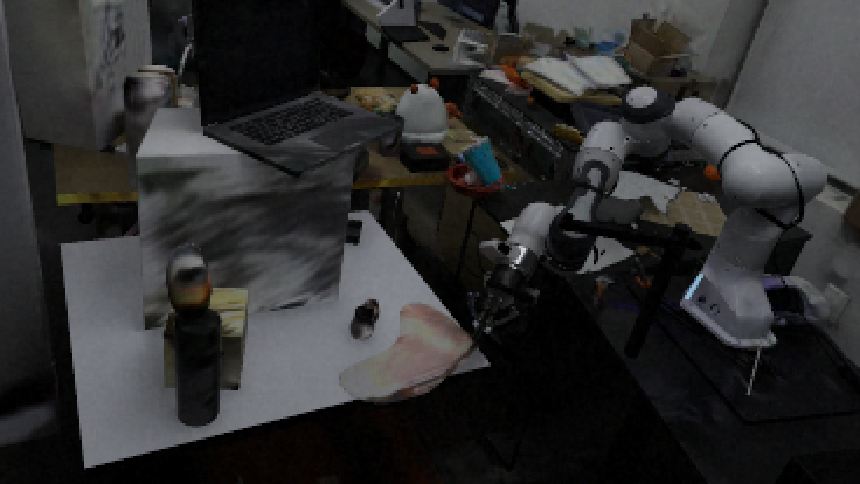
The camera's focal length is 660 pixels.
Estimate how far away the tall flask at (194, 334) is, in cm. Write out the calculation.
True span ≈ 7.3 cm
Opposite edges: (175, 336), (221, 333)
Span in the image = √((221 - 175)² + (336 - 333)²) = 46 px
Depth = focal length · true span / span in the image = 660 · 7.3 / 46 = 104.7 cm
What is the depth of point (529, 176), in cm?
237.3
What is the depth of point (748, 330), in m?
1.431
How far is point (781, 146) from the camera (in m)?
2.727
